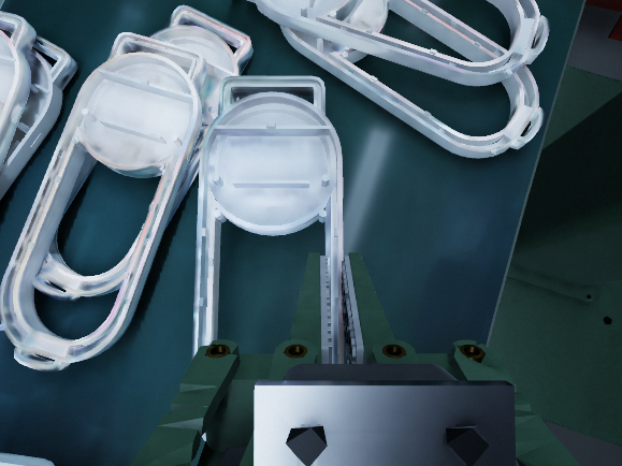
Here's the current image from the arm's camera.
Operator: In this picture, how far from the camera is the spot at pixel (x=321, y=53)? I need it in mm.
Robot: about 259 mm
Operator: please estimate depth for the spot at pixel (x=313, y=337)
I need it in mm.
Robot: about 128 mm
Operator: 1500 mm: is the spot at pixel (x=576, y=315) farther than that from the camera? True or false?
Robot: false
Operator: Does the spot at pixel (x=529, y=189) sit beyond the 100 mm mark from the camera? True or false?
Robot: true
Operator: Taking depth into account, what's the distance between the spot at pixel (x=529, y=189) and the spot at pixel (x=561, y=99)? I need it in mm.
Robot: about 565 mm
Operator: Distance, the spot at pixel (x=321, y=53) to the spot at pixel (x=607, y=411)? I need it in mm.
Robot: about 656 mm
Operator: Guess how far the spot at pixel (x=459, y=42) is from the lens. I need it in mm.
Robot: about 256 mm
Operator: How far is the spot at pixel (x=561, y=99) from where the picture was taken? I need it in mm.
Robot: about 707 mm
